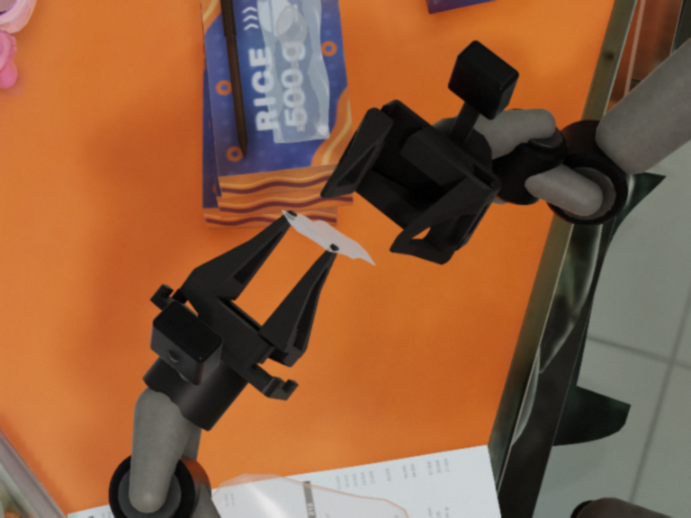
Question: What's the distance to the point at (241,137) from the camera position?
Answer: 2.01 meters

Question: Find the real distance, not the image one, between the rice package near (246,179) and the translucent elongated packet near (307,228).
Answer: 0.32 meters

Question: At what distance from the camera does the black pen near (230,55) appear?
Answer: 2.03 meters

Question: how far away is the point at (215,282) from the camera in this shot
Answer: 1.70 meters

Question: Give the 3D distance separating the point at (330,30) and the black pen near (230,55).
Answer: 0.08 meters

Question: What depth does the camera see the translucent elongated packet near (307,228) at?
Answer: 1.71 meters

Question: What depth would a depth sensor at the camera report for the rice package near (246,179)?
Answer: 2.02 meters

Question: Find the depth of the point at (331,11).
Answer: 2.05 meters

